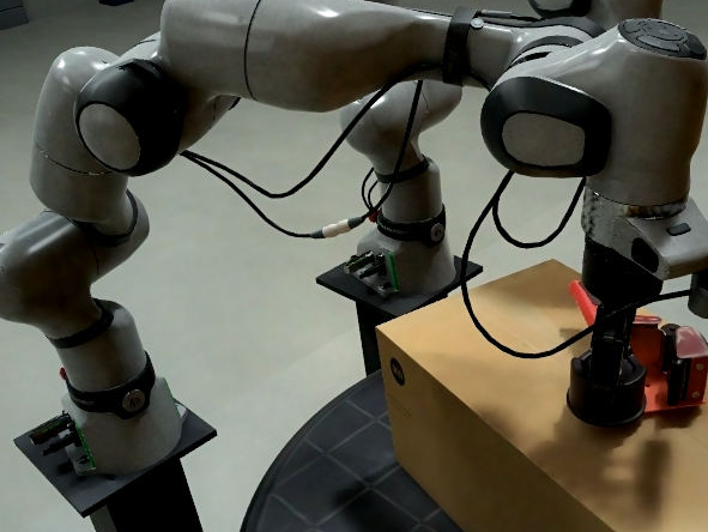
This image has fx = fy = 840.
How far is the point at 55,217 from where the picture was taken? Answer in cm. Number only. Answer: 107.5
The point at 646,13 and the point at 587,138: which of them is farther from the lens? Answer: point at 646,13
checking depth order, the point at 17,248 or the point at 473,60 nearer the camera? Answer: point at 473,60
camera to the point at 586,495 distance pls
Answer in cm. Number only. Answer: 77.8
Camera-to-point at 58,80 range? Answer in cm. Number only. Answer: 89.3
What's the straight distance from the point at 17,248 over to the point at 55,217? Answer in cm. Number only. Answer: 7.1
